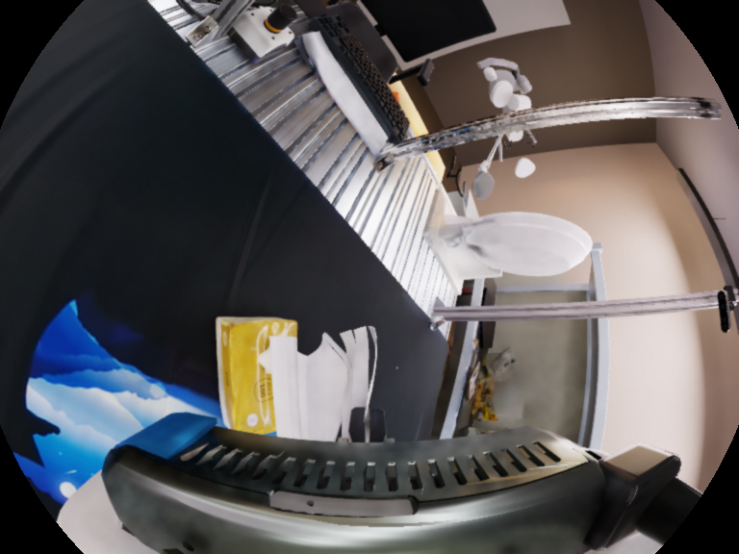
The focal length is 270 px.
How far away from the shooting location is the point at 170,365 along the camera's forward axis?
234mm

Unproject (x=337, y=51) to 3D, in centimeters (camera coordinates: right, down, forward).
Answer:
(-6.6, -46.5, 42.9)

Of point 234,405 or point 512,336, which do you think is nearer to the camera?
point 234,405

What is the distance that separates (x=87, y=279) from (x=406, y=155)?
1.859 feet

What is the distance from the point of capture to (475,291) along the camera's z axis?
1.568m

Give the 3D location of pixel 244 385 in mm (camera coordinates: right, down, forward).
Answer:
(-134, 116, 258)

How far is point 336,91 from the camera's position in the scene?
0.449m

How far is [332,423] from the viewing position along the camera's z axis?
0.617ft

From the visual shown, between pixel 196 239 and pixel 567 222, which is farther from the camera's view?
pixel 567 222

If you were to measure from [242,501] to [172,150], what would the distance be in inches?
13.67

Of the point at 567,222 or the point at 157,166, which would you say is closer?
the point at 157,166

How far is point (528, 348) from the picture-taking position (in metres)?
1.581

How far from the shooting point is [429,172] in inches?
30.52

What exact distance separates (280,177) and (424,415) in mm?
680

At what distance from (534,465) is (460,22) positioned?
5.266 feet

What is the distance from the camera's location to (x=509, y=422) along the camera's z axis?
138.2 centimetres

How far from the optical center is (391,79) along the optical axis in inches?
45.57
